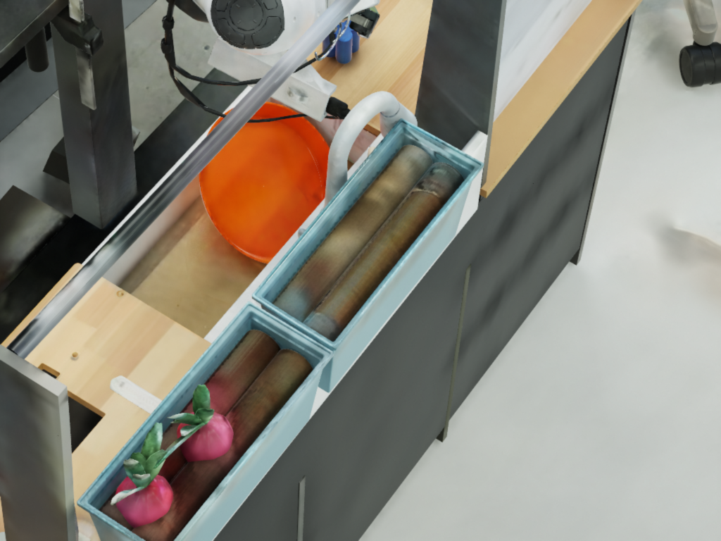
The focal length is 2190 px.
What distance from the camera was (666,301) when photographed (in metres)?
2.995

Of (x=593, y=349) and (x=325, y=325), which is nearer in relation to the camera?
(x=325, y=325)

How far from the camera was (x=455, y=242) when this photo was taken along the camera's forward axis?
2.408m

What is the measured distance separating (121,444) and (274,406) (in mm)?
215

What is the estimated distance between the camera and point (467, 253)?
2475mm

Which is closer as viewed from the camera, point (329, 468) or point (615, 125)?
point (329, 468)

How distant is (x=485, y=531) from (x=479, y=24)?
2.802ft

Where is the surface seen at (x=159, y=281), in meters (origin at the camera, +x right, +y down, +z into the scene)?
(-0.219, 0.012, 2.392)

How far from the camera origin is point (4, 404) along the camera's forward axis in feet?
5.553

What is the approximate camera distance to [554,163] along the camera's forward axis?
261.5 centimetres

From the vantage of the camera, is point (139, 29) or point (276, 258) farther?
point (139, 29)

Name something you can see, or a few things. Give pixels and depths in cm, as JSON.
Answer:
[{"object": "toy radish", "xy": [138, 492], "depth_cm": 195.9}, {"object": "light blue planter", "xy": [355, 236], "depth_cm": 214.2}, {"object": "toy radishes", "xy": [199, 426], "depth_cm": 196.2}]

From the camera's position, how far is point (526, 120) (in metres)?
2.421

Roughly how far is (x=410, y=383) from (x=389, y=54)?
385 mm

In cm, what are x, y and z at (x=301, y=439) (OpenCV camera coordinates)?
(-6.2, 17.5, 227.1)

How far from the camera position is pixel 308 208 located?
2.456 m

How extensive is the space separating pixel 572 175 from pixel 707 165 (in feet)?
1.525

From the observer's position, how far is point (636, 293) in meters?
2.999
